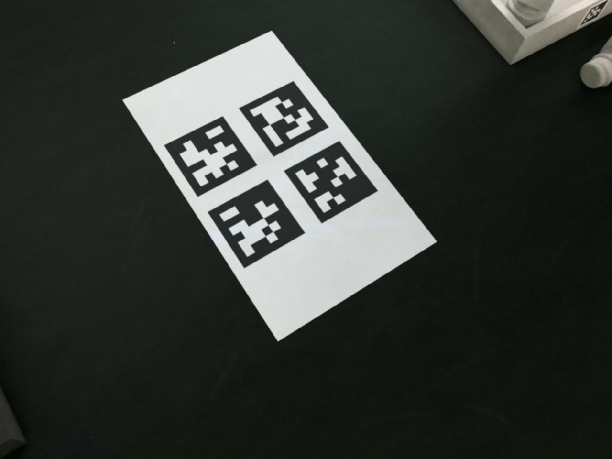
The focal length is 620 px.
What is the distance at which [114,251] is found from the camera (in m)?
0.406

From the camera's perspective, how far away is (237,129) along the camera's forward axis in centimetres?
45.0

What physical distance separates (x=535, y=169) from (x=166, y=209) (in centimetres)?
26.4

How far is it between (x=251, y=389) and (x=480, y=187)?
8.36 inches

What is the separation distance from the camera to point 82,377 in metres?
0.373

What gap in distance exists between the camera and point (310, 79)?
47.2cm

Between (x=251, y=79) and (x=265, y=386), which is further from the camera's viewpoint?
(x=251, y=79)

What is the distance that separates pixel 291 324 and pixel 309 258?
46 millimetres

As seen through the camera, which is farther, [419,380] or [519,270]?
[519,270]

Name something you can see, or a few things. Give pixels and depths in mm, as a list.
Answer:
- white sheet (333, 234): 422 mm

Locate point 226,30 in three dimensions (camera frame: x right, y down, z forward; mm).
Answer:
(-62, -154, 486)

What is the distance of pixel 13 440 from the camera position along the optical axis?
33.8 cm

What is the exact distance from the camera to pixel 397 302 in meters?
0.405

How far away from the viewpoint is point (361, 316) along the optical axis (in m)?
0.400

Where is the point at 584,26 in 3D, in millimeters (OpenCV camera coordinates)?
(227, -166, 511)

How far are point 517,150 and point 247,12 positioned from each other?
0.234 m

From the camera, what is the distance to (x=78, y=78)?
45.9cm

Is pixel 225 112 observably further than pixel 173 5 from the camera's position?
No
